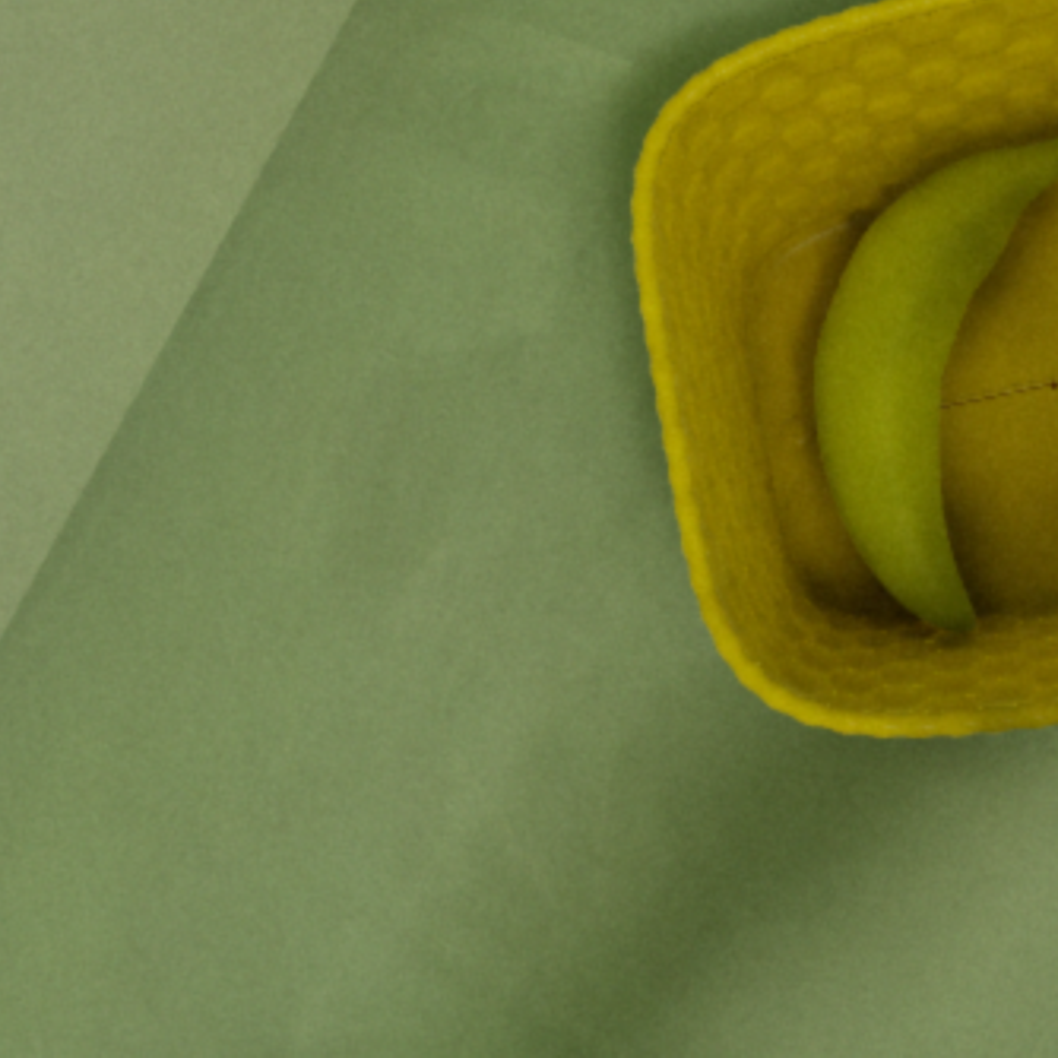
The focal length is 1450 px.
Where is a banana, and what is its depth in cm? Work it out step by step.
Position in the image: (917, 254)
Endpoints: (871, 569), (993, 149)
Size in pixels = sqrt((993 - 871)^2 + (569 - 149)^2) = 437 px
Real size: about 12.6 cm
Depth = focal length * real size / size in pixels = 1450 * 12.6 / 437 = 41.8 cm
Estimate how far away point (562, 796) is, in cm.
47.1
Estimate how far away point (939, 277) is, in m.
0.417
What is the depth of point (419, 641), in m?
0.489
